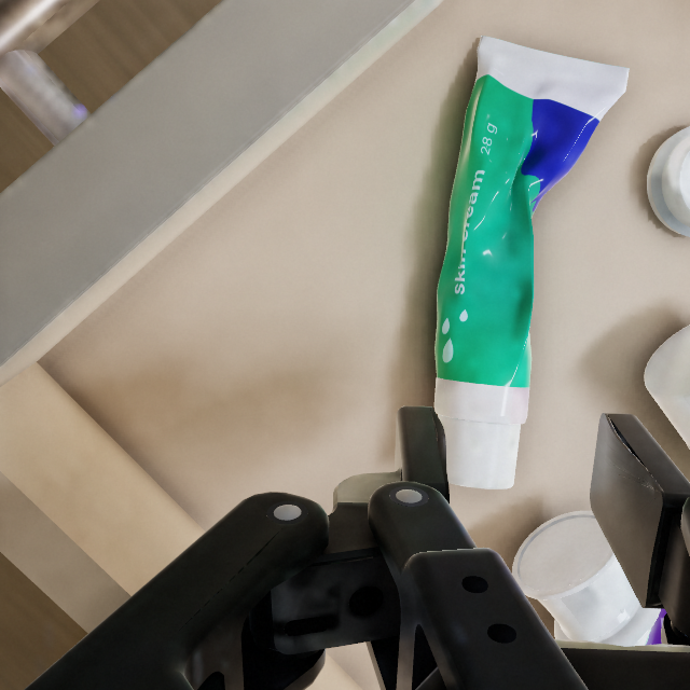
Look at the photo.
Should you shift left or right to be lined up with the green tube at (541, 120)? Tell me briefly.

Should be right.

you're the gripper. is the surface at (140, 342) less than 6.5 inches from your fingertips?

Yes.

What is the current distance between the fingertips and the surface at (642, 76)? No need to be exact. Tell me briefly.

About 5 inches.

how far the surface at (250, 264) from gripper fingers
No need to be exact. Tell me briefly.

I'd put it at 3 inches.

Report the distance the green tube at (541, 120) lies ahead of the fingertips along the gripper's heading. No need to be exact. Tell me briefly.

Around 3 inches forward.

